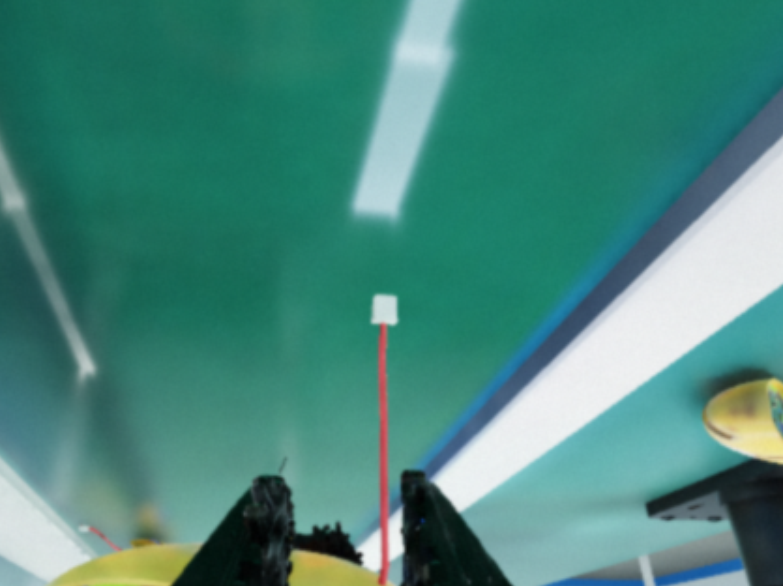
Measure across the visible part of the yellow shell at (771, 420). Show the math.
Actual size ≈ 3.6 cm
Opposite edges: (762, 458), (781, 382)
Apparent size = √((781 - 762)² + (458 - 382)²) = 78 px
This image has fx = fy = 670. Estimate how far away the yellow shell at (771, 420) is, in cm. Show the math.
Distance = focal length × actual size / apparent size = 670 × 3.6 / 78 = 30.9 cm
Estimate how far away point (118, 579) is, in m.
0.147
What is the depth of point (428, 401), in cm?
34.9
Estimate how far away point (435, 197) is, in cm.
20.1
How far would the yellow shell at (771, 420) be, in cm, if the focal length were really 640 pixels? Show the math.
Distance = focal length × actual size / apparent size = 640 × 3.6 / 78 = 29.5 cm
